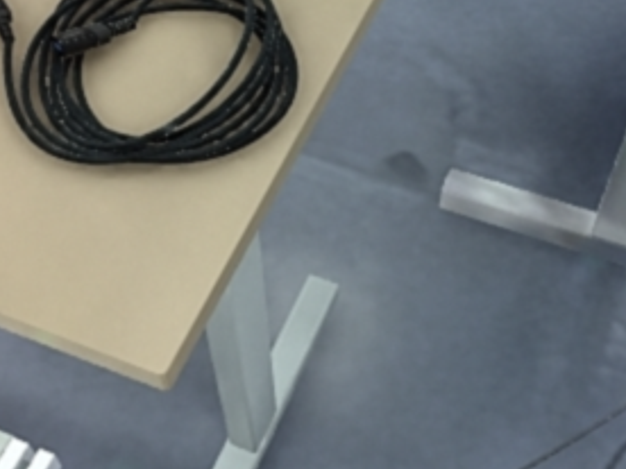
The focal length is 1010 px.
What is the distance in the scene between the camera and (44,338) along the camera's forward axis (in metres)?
0.497

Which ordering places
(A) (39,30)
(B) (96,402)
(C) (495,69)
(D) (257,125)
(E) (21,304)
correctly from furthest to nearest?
(C) (495,69), (B) (96,402), (A) (39,30), (D) (257,125), (E) (21,304)

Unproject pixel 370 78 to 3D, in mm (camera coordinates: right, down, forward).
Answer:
(100, -271, 1748)

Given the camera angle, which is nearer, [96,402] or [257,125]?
[257,125]

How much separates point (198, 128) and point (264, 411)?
796mm

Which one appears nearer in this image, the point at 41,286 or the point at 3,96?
the point at 41,286

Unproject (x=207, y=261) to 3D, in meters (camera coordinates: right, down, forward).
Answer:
(-0.053, 0.014, 0.510)

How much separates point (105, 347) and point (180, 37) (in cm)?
20.6

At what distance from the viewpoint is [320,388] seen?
4.665 feet

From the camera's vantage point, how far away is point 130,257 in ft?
1.679

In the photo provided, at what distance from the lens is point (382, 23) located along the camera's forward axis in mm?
1821

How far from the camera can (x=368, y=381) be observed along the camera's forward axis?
1.426 metres

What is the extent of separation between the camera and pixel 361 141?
5.478 ft

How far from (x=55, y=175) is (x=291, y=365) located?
0.888 metres

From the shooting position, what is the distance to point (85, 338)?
1.595 ft

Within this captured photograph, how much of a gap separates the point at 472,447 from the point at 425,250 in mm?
325

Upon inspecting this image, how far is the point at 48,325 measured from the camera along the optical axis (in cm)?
49.1
